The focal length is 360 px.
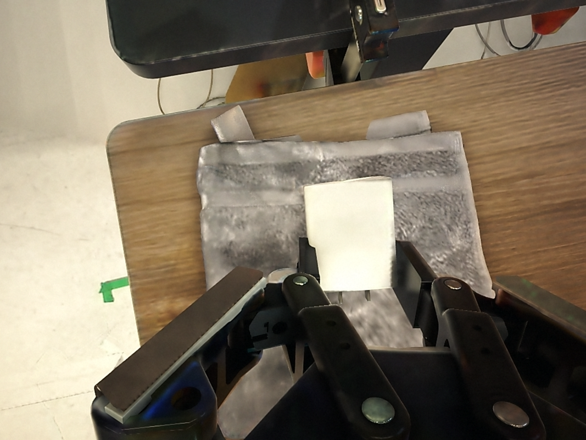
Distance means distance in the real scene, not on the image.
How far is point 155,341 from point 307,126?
7.29 inches

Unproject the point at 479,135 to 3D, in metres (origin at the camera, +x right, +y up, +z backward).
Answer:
(0.126, 0.057, -0.243)

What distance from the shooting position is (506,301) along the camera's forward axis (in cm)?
11.4

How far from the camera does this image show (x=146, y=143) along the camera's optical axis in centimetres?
23.5

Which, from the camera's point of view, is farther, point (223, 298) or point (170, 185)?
point (170, 185)

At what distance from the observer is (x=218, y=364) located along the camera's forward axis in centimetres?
9.7

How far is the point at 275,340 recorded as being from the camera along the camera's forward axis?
0.393 ft

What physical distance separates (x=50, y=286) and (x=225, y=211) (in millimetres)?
923

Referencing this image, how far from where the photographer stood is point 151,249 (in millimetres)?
231

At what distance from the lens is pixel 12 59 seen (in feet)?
3.12

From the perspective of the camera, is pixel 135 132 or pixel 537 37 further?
pixel 537 37

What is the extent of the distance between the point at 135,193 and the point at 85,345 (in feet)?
2.83

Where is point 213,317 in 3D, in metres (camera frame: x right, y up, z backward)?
(-0.021, -0.025, -0.094)

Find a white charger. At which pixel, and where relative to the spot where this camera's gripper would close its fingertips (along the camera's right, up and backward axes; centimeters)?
[367,246], offset (0.5, 0.7, 1.7)

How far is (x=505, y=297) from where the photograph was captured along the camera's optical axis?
0.12 m

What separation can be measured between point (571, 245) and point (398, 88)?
156mm

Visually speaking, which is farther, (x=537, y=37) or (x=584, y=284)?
(x=537, y=37)

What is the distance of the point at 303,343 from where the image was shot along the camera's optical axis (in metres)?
0.10
